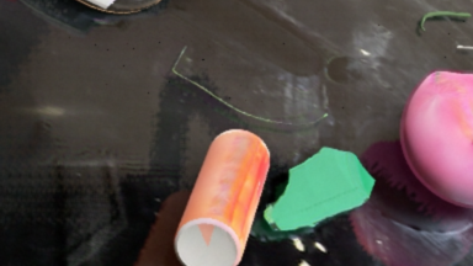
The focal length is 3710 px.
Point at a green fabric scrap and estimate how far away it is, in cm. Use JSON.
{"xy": [324, 176], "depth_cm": 110.5}
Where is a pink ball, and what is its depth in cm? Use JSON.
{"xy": [440, 136], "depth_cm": 111.8}
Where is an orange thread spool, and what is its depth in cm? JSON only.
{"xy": [210, 230], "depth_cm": 102.4}
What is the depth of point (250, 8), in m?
1.149
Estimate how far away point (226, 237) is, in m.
1.024
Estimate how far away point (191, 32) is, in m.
1.122
